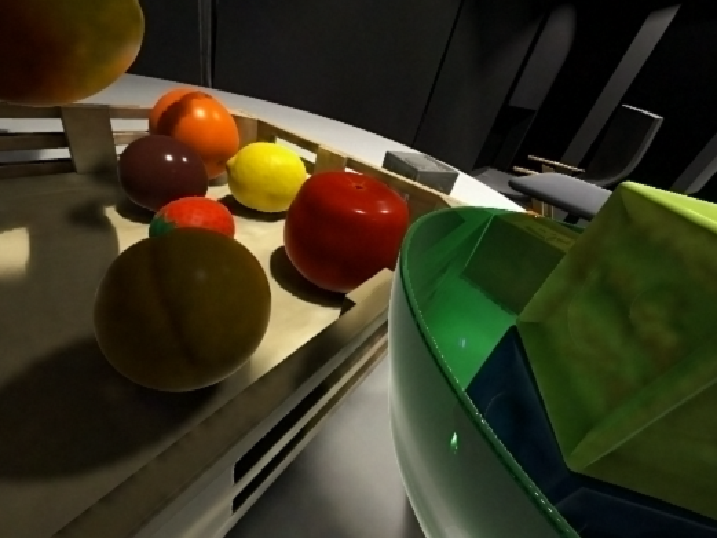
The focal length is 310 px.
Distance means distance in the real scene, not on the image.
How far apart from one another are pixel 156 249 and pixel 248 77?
3.651 ft

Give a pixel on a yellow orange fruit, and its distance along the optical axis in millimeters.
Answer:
(198,282), 91 millimeters

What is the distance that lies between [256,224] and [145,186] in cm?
7.6

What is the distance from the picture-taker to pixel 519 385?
0.355 feet

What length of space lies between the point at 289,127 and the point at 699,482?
602 millimetres

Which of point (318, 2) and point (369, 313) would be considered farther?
point (318, 2)

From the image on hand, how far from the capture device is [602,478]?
0.244 feet

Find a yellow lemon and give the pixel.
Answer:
(275,168)

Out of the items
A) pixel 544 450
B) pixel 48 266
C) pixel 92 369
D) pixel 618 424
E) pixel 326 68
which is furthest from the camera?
pixel 326 68

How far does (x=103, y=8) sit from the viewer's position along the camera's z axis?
6.8 cm

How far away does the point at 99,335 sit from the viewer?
8.8cm

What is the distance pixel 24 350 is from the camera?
0.361ft

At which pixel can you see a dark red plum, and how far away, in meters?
(156,157), 0.181 meters

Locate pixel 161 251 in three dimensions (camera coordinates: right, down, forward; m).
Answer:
(-0.062, -0.006, 0.093)

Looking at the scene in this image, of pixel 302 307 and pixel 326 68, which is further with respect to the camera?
pixel 326 68

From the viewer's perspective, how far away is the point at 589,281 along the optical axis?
0.306 ft

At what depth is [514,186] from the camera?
138.3cm

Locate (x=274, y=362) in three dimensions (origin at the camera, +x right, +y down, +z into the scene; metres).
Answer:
(-0.039, 0.042, 0.138)

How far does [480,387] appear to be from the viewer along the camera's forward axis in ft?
0.427

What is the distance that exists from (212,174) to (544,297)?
0.845ft
